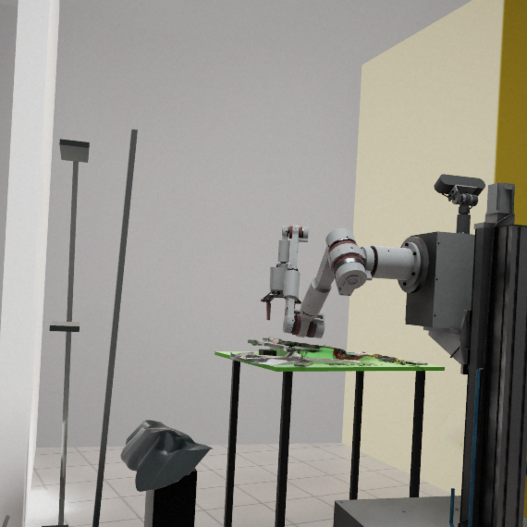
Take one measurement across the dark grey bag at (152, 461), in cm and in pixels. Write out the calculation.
Actual size ≈ 25.7 cm
Edge pixels: (135, 481), (180, 431)
Size in pixels = √((180 − 135)² + (481 − 431)²) = 67 px
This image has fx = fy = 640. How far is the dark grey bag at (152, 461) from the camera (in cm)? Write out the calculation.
Distance = focal length × actual size / size in pixels = 640 × 25.7 / 67 = 245.5 cm
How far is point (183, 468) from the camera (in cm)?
232.0
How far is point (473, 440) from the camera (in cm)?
165.4
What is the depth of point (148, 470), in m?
2.36
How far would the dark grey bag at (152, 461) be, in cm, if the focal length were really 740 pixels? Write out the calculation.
Distance = focal length × actual size / size in pixels = 740 × 25.7 / 67 = 283.9 cm
